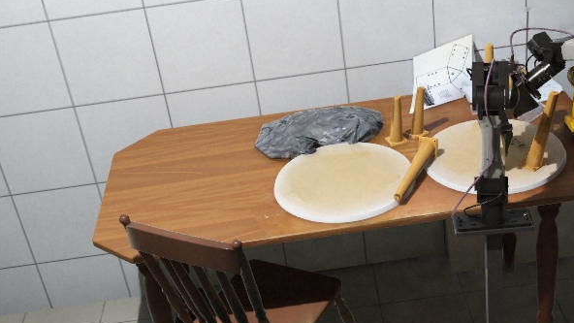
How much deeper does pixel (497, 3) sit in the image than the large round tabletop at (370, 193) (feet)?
1.4 feet
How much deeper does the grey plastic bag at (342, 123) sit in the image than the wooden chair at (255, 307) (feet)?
1.7 feet
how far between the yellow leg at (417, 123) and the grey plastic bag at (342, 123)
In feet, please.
0.8 feet
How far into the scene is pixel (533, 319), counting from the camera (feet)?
10.0 feet
